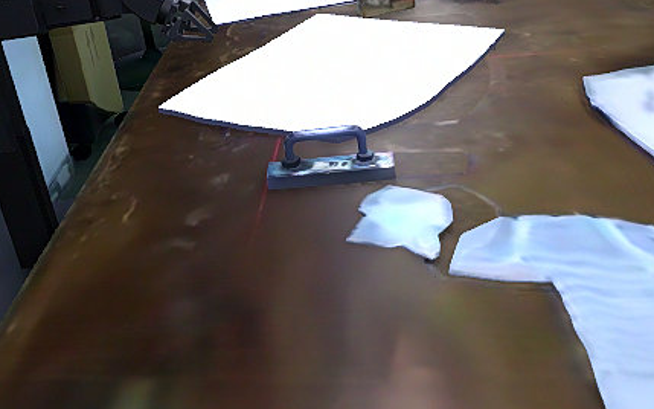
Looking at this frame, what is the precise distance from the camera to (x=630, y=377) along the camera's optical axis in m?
0.83

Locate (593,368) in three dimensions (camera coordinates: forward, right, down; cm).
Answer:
(85.3, 27.1, 16.7)

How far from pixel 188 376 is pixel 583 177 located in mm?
629

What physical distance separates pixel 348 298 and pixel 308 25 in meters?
1.02

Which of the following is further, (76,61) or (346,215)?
(76,61)

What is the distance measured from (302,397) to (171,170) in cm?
59.0

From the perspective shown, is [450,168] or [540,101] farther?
[540,101]

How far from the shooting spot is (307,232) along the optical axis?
1139 mm

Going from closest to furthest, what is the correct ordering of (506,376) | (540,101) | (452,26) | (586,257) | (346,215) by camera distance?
(506,376)
(586,257)
(346,215)
(540,101)
(452,26)

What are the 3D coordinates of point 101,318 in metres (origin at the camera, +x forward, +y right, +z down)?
(1.017, -0.275, 0.139)

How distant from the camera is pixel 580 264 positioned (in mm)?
1005

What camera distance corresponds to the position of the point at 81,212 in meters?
1.25

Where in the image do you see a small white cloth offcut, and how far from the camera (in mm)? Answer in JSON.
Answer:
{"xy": [400, 211], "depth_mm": 1150}

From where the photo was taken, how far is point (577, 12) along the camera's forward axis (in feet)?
5.90

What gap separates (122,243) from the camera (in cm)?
116.4

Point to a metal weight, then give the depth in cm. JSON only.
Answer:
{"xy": [281, 171], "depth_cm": 125.3}

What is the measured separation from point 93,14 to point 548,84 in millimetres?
919

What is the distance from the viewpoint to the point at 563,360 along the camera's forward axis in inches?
34.32

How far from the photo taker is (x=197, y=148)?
140.4 cm
